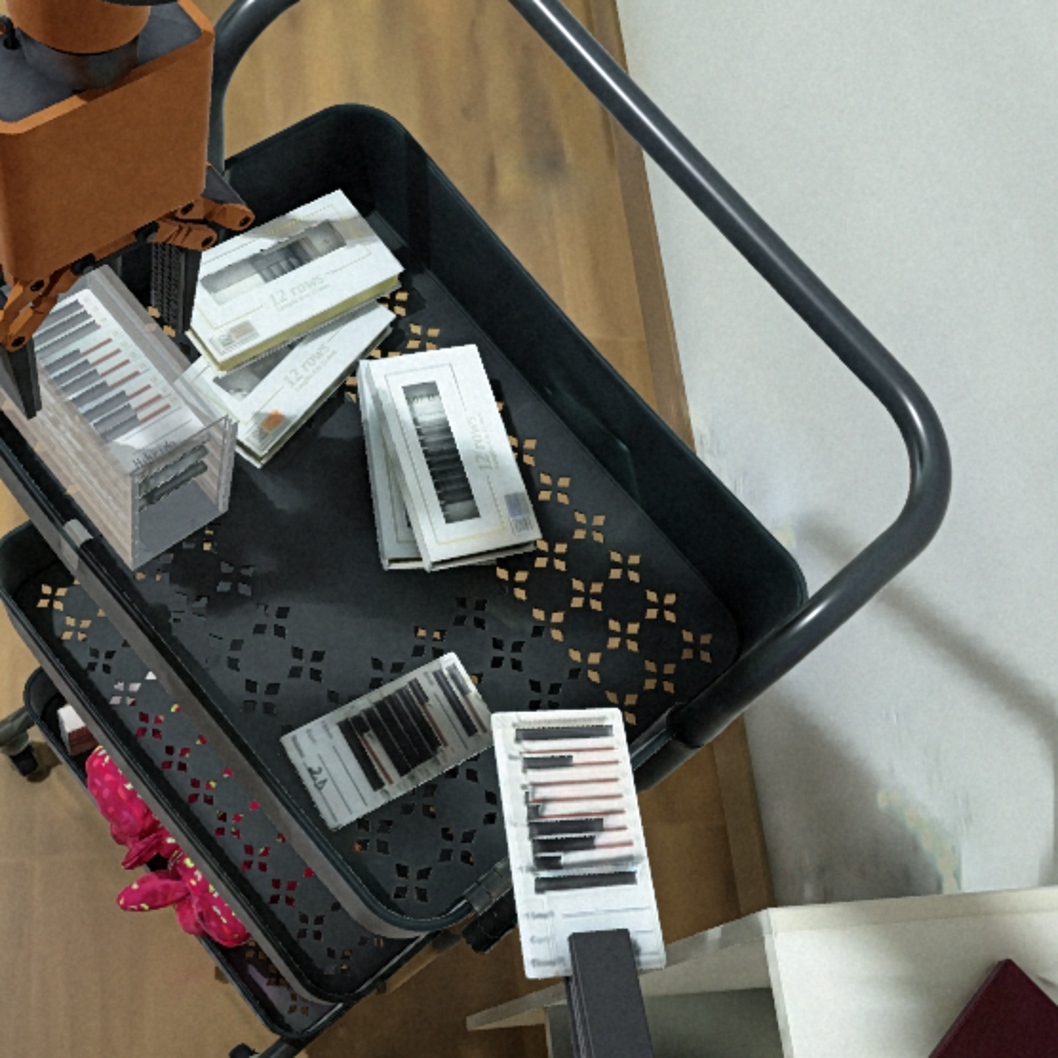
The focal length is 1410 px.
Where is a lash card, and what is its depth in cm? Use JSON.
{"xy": [604, 849], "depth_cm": 51.2}
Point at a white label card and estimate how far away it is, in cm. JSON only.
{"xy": [383, 756], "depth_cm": 67.7}
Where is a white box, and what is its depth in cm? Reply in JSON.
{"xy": [387, 497], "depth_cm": 72.2}
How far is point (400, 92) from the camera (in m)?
1.715
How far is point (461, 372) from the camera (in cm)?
74.7
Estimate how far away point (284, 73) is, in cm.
168.5
